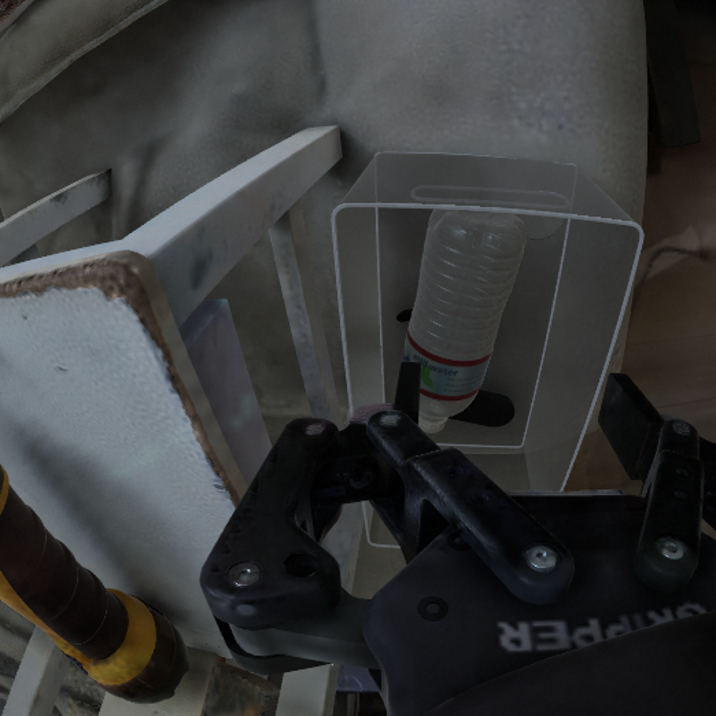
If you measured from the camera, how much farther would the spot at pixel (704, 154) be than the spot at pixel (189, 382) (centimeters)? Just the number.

47.7

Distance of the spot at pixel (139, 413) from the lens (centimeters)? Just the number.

14.0

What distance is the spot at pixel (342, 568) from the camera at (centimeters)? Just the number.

31.9

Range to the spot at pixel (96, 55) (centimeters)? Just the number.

34.0

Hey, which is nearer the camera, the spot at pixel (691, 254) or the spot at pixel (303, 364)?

spot at pixel (303, 364)

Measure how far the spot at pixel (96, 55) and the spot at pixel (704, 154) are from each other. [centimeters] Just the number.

90.3

